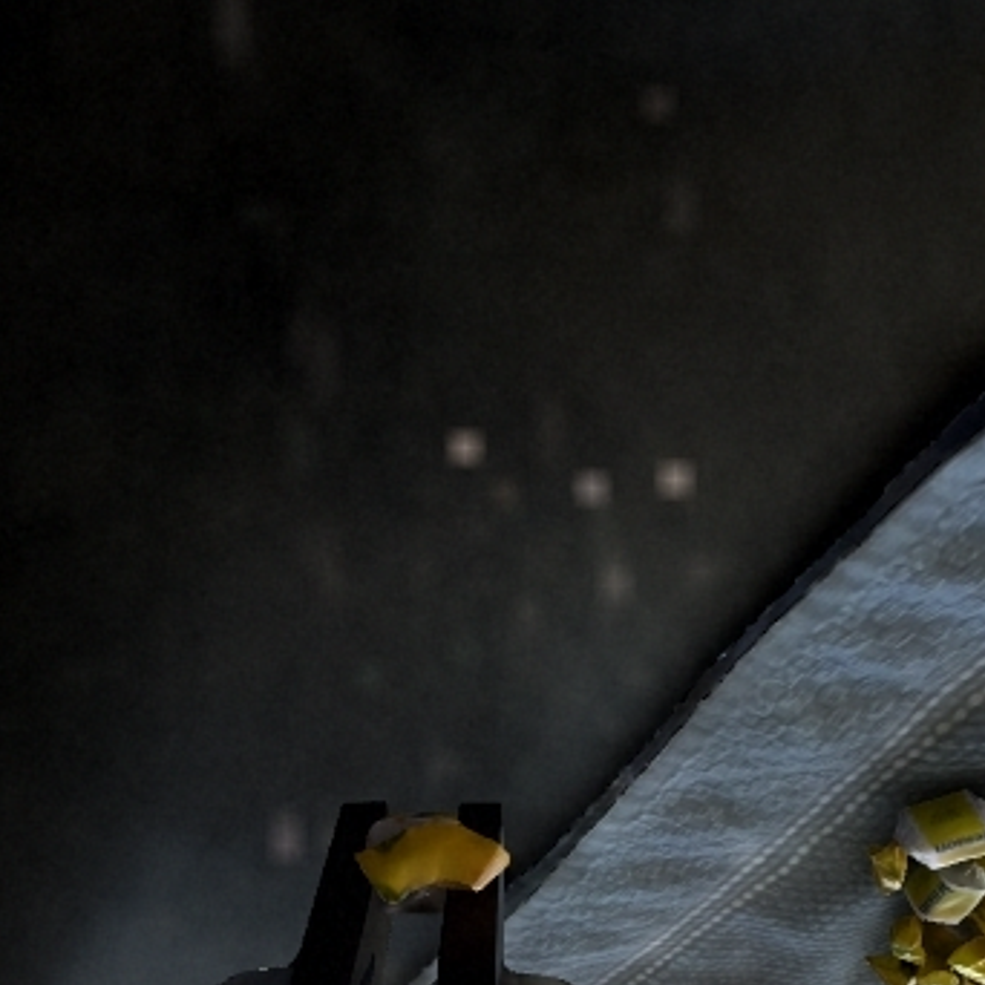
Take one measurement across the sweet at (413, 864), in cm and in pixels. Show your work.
Real size ≈ 1.4 cm
Opposite edges: (374, 884), (477, 833)
Size in pixels = √((477 - 374)² + (884 - 833)²) = 115 px
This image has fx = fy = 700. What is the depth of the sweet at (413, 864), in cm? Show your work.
Distance = focal length × real size / size in pixels = 700 × 1.4 / 115 = 8.5 cm
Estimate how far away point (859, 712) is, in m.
0.179
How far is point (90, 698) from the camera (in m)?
0.194
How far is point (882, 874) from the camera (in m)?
0.189
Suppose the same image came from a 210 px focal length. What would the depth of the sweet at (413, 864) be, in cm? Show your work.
Distance = focal length × real size / size in pixels = 210 × 1.4 / 115 = 2.6 cm
